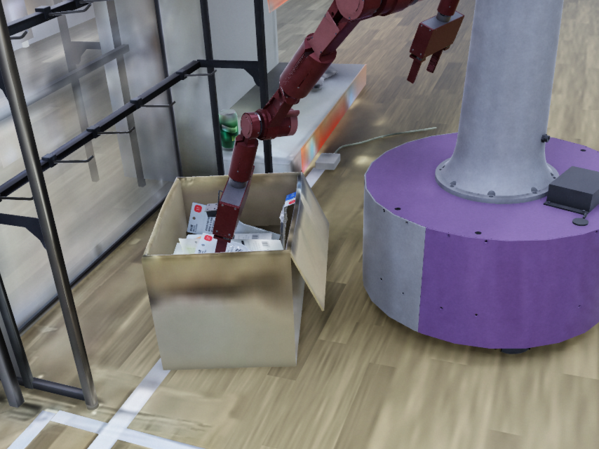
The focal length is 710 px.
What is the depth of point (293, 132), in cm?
139.8
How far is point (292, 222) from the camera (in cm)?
146.9
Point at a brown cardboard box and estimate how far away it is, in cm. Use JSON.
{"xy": [210, 290], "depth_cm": 143.0}
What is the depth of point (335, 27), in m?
1.107
